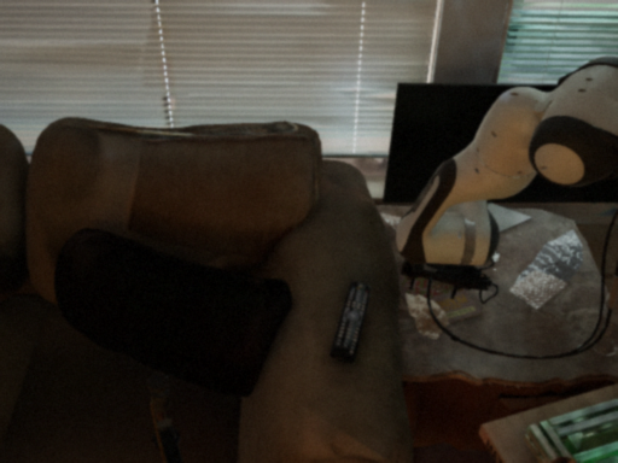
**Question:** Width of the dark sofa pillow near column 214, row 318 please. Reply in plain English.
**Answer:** Somewhere near 0.25 m.

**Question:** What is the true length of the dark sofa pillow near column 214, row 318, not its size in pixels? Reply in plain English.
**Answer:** Around 0.49 m, longest side.

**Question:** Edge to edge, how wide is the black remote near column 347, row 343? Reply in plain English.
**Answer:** Maybe 0.05 m.

